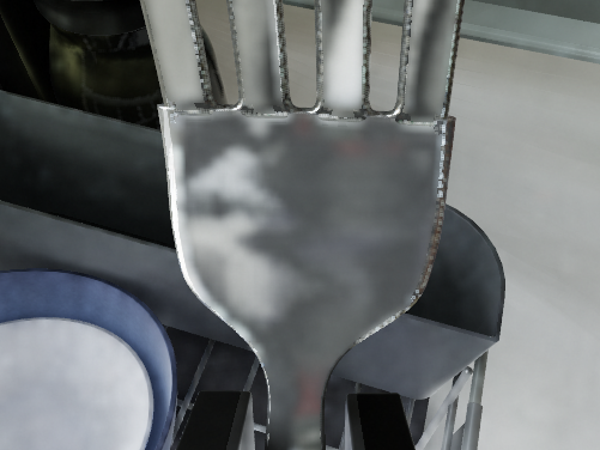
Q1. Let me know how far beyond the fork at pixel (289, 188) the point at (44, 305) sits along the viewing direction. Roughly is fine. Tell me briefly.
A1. 10 in farther.

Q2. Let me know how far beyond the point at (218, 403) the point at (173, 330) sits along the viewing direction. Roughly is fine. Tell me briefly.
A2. 12 in farther.

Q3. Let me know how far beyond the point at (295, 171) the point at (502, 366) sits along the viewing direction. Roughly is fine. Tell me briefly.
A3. 13 in farther.

